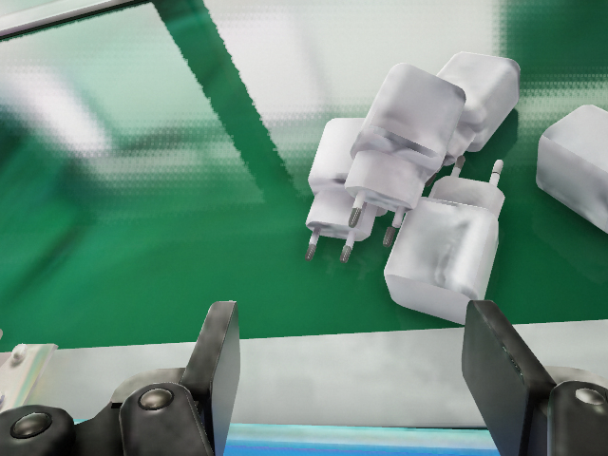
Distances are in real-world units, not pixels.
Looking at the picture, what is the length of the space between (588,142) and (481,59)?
3.39 inches

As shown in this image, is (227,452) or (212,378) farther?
(227,452)

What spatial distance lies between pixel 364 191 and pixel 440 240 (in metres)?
0.039

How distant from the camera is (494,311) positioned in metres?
0.116

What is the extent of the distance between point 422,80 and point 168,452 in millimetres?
200

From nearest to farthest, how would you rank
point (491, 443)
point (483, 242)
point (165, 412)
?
1. point (165, 412)
2. point (491, 443)
3. point (483, 242)

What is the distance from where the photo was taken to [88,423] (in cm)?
8.6

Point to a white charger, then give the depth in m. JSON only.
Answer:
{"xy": [428, 119], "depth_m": 0.222}

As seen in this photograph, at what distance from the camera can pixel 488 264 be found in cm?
20.8

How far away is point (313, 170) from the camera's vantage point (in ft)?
0.836

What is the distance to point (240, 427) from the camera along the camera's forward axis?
0.182 meters

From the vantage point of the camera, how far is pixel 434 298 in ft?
0.669

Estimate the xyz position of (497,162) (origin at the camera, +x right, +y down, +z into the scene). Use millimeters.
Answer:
(92, -31, 239)

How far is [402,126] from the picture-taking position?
0.218 metres

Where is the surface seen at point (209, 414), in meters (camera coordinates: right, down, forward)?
(-0.017, 0.034, 0.092)

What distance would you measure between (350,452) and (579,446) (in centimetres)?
10.9

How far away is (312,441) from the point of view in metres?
0.172

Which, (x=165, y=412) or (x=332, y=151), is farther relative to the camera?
(x=332, y=151)
